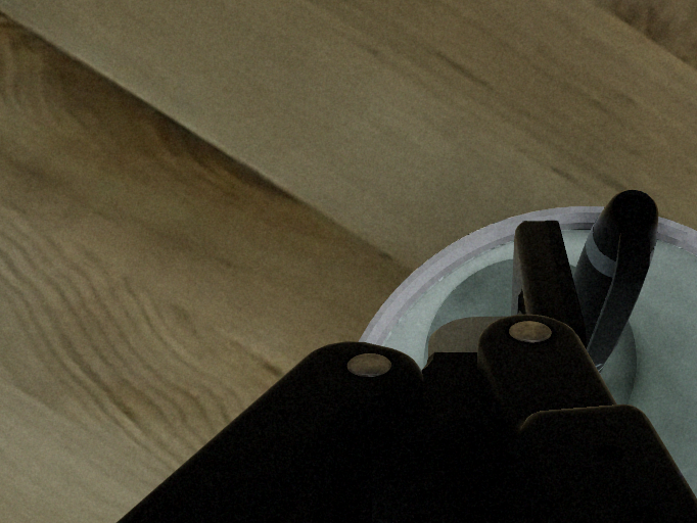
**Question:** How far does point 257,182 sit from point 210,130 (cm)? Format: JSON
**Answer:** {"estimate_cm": 1.8}

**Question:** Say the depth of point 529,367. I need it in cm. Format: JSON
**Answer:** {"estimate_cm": 11.8}

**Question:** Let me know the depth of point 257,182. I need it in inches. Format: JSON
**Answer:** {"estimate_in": 11.8}

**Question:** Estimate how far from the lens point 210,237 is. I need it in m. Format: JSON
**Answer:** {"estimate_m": 0.302}

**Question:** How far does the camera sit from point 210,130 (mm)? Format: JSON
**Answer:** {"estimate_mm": 300}

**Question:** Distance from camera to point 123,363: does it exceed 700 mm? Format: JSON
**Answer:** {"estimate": false}

